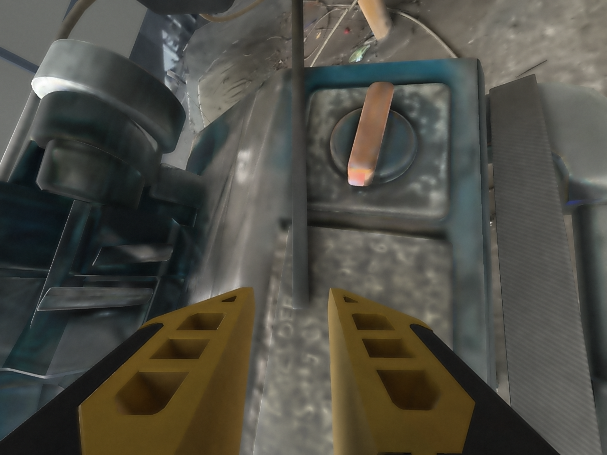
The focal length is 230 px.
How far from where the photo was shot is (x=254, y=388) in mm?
126

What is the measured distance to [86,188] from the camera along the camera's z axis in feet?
0.435

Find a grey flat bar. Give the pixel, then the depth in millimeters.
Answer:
(298, 250), 116 millimeters

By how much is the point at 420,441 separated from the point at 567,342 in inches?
5.69

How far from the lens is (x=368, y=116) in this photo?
11.6cm

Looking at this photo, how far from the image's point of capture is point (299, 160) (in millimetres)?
128

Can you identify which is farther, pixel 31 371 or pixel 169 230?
pixel 169 230

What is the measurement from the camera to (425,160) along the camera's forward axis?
13.3 cm

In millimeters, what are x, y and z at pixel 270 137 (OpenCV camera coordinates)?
(-24, -64, 161)

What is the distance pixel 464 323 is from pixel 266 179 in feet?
0.458

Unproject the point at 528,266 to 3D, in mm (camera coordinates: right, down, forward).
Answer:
(130, 23, 130)

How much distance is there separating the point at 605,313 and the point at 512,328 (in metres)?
0.043

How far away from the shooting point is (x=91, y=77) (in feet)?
0.465

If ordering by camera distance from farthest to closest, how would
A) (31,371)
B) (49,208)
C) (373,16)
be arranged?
(373,16), (49,208), (31,371)

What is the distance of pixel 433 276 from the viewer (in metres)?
0.120

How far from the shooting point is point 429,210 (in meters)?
0.126

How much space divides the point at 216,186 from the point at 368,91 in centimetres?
14.3

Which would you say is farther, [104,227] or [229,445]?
[104,227]
